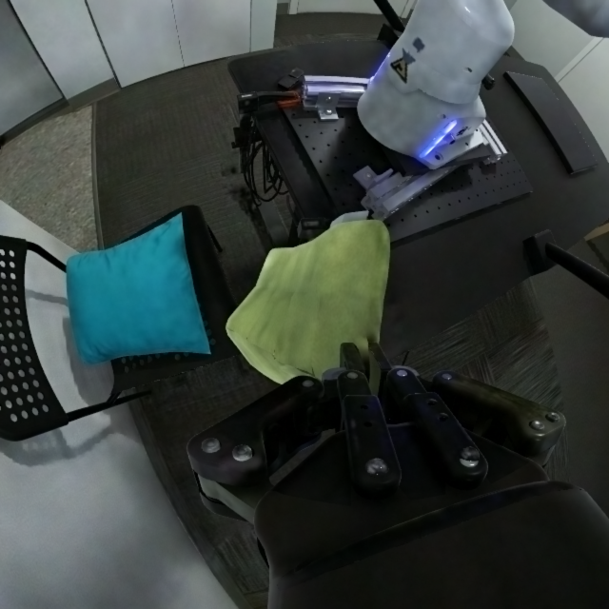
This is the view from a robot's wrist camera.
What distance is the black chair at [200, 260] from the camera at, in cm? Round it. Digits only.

67

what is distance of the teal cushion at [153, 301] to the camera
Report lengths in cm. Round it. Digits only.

55

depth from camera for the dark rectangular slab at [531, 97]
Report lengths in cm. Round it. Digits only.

54

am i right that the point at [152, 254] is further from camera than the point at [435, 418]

yes

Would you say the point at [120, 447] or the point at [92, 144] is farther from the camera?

point at [92, 144]

